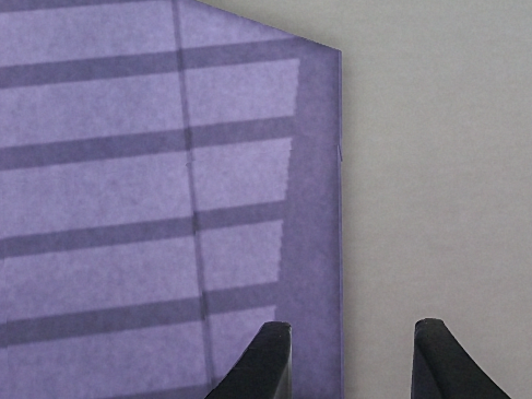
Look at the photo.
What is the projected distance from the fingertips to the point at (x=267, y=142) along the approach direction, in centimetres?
7.4 centimetres
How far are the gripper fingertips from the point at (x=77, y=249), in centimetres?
9.9 centimetres
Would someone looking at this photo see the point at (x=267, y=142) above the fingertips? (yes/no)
yes
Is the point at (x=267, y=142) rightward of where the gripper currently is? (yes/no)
no
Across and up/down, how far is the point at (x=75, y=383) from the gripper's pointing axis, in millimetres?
left: 82 millimetres, then down: 36 millimetres
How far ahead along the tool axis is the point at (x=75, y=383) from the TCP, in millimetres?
36 millimetres
